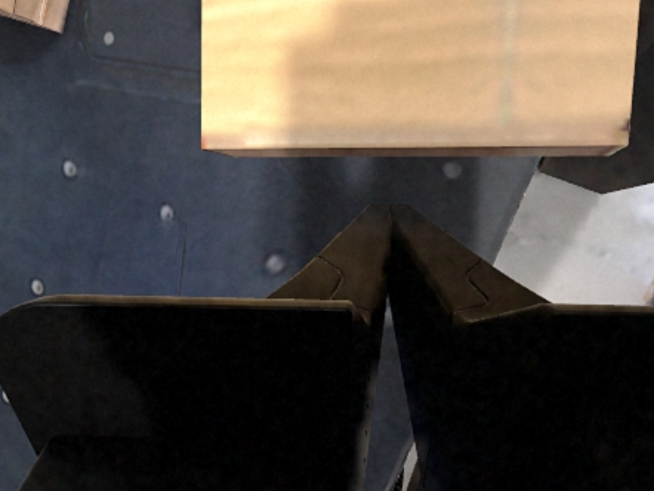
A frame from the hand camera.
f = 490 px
The range from the camera to pixel [361, 235] is 86 mm.
The estimated depth of pixel [339, 275] from the camera is 70 mm.
Along the camera's viewing axis, pixel [326, 132] is 106 mm out.
